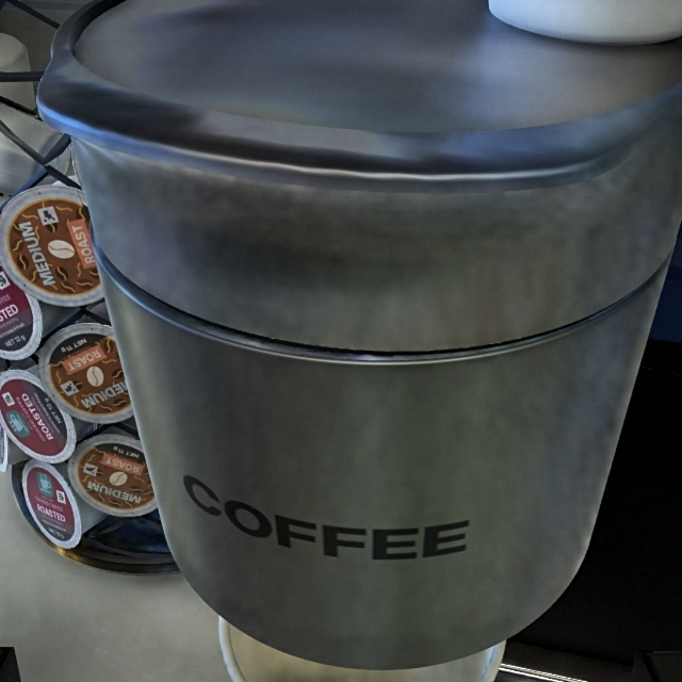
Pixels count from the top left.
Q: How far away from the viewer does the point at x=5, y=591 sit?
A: Its depth is about 16.9 inches.
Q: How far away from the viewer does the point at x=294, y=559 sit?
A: Its depth is about 6.0 inches.
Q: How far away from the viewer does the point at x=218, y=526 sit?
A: Its depth is about 6.2 inches.
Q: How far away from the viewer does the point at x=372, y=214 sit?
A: Its depth is about 3.9 inches.
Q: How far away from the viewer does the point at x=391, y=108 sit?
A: Its depth is about 4.2 inches.
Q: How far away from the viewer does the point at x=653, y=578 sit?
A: Its depth is about 12.1 inches.
